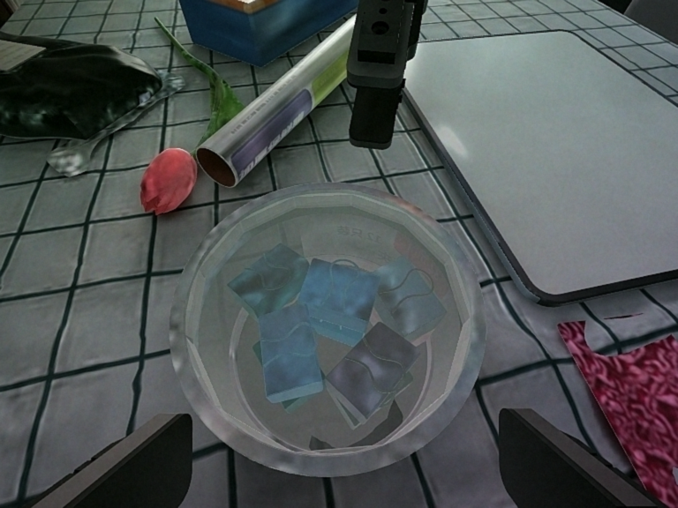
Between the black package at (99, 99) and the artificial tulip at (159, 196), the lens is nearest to the artificial tulip.
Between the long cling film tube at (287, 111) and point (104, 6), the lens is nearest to the long cling film tube at (287, 111).
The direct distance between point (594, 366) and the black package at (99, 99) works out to 35.8 cm.
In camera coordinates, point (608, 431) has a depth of 13.9 cm.
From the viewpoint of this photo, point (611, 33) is 36.5 cm away.
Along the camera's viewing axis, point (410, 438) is 8.2 cm out.
